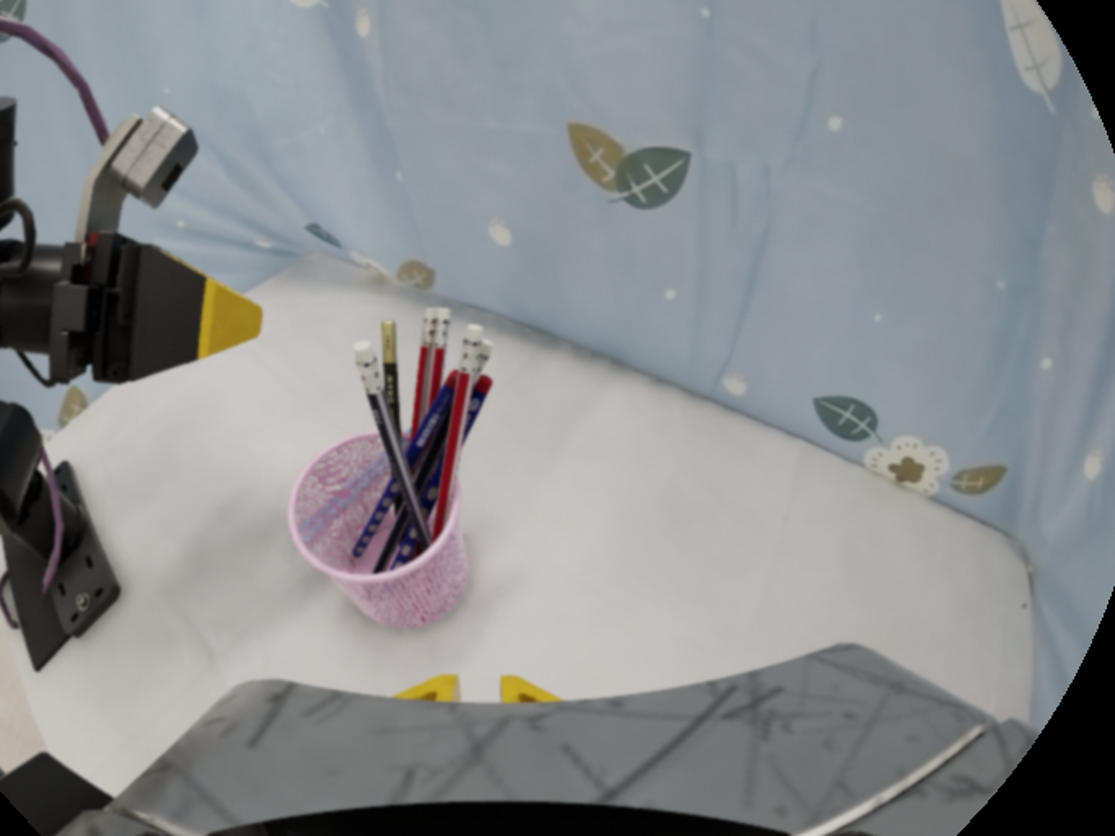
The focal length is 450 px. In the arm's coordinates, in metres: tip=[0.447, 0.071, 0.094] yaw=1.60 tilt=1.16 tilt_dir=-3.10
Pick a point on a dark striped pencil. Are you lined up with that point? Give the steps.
Dark striped pencil: at (367, 359)
Where the gripper would land, going straight down: (497, 716)
Error right in the image ≈ -0.039 m
Error up in the image ≈ 0.095 m
Image right, in the arm's axes = (cos(yaw), sin(yaw)) = (cos(1.60), sin(1.60)) = (-0.029, 1.000)
Image up, in the arm's axes = (-sin(yaw), cos(yaw)) = (-1.000, -0.029)
Move = error right × image right + error up × image up = -0.039 × (-0.029, 1.000) + 0.095 × (-1.000, -0.029) = (-0.094, -0.042) m
Target = tip + move = (0.447, 0.071) + (-0.094, -0.042) = (0.353, 0.029) m
Length of the move = √((-0.094)² + (-0.042)²) = 0.103 m
Lined up (within 0.02 m)? 0.103 ≥ 0.02, so no
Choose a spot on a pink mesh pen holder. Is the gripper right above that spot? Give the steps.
Pink mesh pen holder: at (348, 579)
Where the gripper would land, going straight down: (497, 716)
Error right in the image ≈ -0.063 m
Error up in the image ≈ 0.050 m
Image right, in the arm's axes = (cos(yaw), sin(yaw)) = (cos(1.60), sin(1.60)) = (-0.029, 1.000)
Image up, in the arm's axes = (-sin(yaw), cos(yaw)) = (-1.000, -0.029)
Move = error right × image right + error up × image up = -0.063 × (-0.029, 1.000) + 0.050 × (-1.000, -0.029) = (-0.048, -0.064) m
Target = tip + move = (0.447, 0.071) + (-0.048, -0.064) = (0.399, 0.007) m
Length of the move = √((-0.048)² + (-0.064)²) = 0.080 m
Lined up (within 0.02 m)? 0.080 ≥ 0.02, so no
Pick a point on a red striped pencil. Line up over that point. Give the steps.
Red striped pencil: at (465, 378)
Where the gripper would land, going straight down: (497, 716)
Error right in the image ≈ -0.009 m
Error up in the image ≈ 0.114 m
Image right, in the arm's axes = (cos(yaw), sin(yaw)) = (cos(1.60), sin(1.60)) = (-0.029, 1.000)
Image up, in the arm's axes = (-sin(yaw), cos(yaw)) = (-1.000, -0.029)
Move = error right × image right + error up × image up = -0.009 × (-0.029, 1.000) + 0.114 × (-1.000, -0.029) = (-0.114, -0.012) m
Target = tip + move = (0.447, 0.071) + (-0.114, -0.012) = (0.333, 0.059) m
Length of the move = √((-0.114)² + (-0.012)²) = 0.115 m
Already lined up (within 0.02 m)? 0.115 ≥ 0.02, so no
